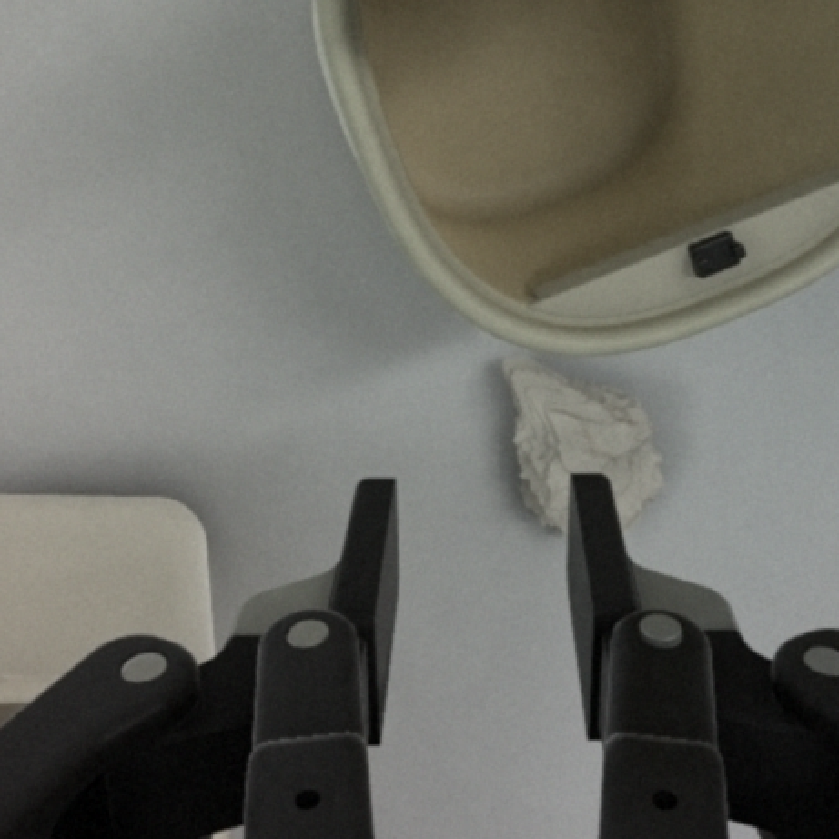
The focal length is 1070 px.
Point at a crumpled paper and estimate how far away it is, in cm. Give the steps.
Pixel: (579, 439)
Edges: (517, 453), (653, 433)
Size in pixels = √((653 - 517)² + (453 - 433)²) = 137 px
True size ≈ 4.7 cm
Depth = focal length × true size / size in pixels = 1070 × 4.7 / 137 = 36.7 cm
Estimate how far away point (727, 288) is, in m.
0.246
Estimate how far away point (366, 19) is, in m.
0.342
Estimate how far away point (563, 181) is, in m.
0.365
